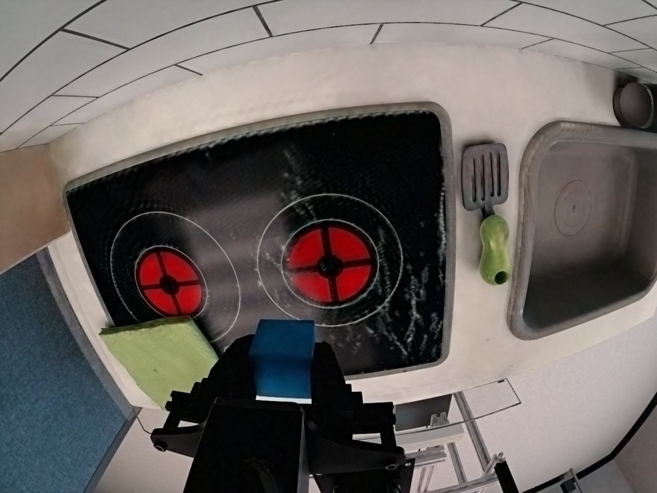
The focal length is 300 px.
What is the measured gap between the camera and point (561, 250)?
25.5 centimetres

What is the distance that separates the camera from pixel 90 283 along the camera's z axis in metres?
0.197

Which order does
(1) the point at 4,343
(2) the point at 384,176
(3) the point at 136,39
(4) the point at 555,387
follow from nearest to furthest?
1. (3) the point at 136,39
2. (2) the point at 384,176
3. (1) the point at 4,343
4. (4) the point at 555,387

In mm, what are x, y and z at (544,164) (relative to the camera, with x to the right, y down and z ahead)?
(202, -76, 223)

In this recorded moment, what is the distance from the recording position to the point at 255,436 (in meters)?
0.069

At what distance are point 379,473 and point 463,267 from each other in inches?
11.80

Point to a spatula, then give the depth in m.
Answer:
(499, 269), 0.167 m

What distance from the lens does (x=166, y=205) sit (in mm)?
170

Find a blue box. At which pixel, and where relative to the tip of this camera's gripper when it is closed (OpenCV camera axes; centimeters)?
[274, 351], offset (-0.3, -0.8, -2.2)

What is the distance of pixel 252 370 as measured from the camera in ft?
0.431

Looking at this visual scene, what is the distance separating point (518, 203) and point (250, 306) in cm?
19.5

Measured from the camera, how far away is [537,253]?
0.256 m

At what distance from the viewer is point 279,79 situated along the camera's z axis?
14.8 centimetres

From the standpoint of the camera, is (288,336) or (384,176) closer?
(288,336)

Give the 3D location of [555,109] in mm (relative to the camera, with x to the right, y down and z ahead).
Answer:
(154, -93, 148)

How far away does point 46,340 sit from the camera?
258 millimetres

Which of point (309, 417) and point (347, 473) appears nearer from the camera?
point (309, 417)

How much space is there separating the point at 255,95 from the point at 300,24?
59 mm

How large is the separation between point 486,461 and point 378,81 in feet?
2.231
